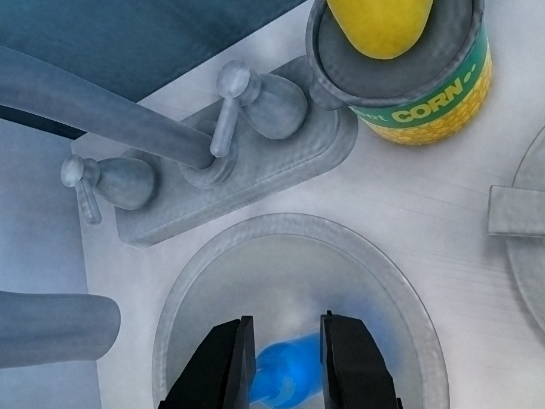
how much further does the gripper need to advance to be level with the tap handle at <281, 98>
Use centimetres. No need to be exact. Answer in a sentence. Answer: Moving straight along its axis, the tool tip reaches the level of the tap handle at <281, 98> after 8 cm.
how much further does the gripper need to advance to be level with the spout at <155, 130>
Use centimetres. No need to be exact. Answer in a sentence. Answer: Moving straight along its axis, the tool tip reaches the level of the spout at <155, 130> after 7 cm.
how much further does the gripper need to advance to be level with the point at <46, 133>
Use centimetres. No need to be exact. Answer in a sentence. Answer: Moving straight along its axis, the tool tip reaches the level of the point at <46, 133> after 18 cm.
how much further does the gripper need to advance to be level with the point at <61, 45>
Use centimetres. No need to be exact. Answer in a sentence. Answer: Moving straight along its axis, the tool tip reaches the level of the point at <61, 45> after 13 cm.
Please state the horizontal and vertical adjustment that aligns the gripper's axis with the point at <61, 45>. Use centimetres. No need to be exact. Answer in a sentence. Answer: Aligning the claw with the point at <61, 45> in the end effector's frame takes 12 cm left and 8 cm up.
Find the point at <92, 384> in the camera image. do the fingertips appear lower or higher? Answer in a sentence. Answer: In the camera image, the fingertips appear higher than the point at <92, 384>.
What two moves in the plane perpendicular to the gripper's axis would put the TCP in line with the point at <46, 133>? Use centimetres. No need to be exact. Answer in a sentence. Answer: The in-plane displacement from the gripper axis to the point at <46, 133> amounts to 17 cm left and 2 cm up.
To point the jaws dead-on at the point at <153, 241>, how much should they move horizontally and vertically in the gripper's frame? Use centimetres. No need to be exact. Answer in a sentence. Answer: The alignment correction needed for the point at <153, 241> in the tool frame is 8 cm left and 3 cm down.
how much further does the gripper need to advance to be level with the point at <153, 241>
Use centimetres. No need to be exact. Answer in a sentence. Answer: Moving straight along its axis, the tool tip reaches the level of the point at <153, 241> after 12 cm.
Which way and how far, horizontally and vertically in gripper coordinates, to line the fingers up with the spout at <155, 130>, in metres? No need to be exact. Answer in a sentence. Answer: In the gripper's frame, pointing the fingers straight at the spout at <155, 130> calls for a shift of 0.06 m left and 0.05 m up.
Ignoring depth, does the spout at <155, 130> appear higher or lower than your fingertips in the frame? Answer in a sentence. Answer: In the frame, the spout at <155, 130> appears higher than the fingertips.
